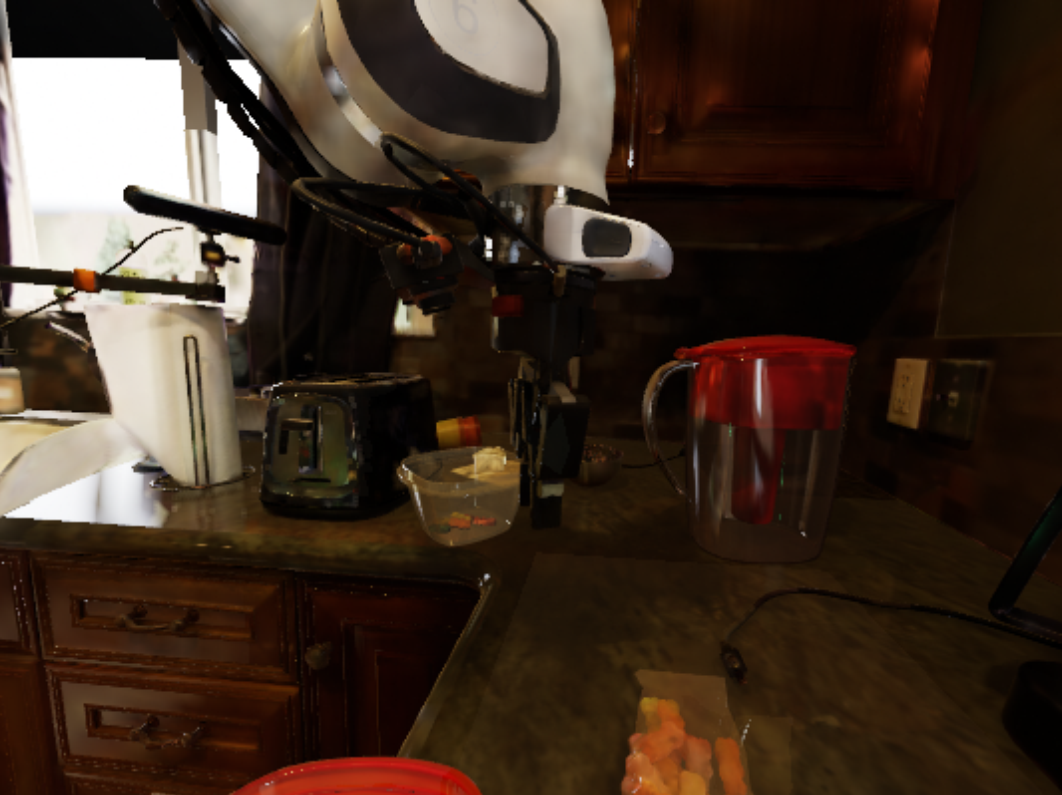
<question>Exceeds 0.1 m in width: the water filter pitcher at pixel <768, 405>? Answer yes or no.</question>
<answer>yes</answer>
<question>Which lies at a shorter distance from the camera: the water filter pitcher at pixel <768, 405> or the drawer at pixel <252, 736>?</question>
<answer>water filter pitcher</answer>
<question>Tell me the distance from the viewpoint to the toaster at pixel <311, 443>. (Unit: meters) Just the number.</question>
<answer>0.551</answer>
